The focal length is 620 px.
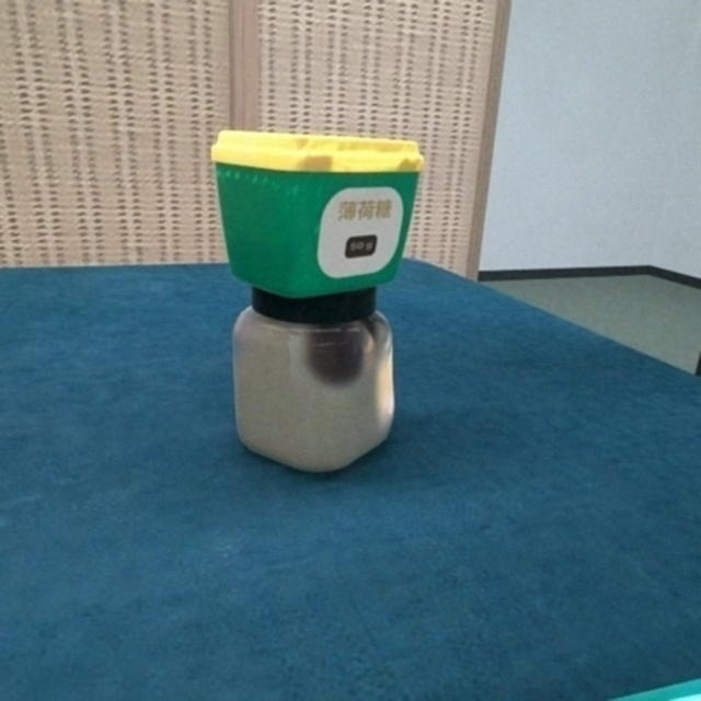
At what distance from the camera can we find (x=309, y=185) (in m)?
0.257

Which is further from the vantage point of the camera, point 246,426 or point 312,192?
point 246,426

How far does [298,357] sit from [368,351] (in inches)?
1.52

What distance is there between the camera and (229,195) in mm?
285

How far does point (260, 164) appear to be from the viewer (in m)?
0.260

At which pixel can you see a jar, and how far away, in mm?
(311, 416), 306 mm

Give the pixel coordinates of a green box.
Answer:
[336,195]

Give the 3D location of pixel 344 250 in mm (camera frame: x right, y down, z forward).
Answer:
(-3, -46, 283)

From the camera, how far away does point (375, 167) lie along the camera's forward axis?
0.275m

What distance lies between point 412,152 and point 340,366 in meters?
0.108

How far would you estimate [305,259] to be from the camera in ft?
0.891

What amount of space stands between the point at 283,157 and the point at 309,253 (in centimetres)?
4.2

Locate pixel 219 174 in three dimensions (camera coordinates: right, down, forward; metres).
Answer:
(-0.061, -0.082, 0.287)

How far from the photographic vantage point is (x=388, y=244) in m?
0.303

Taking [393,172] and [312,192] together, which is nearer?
[312,192]

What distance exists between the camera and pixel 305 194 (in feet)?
0.848

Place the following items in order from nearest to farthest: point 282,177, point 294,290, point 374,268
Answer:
point 282,177 → point 294,290 → point 374,268

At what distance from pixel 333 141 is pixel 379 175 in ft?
0.098

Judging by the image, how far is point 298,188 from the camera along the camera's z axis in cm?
25.7
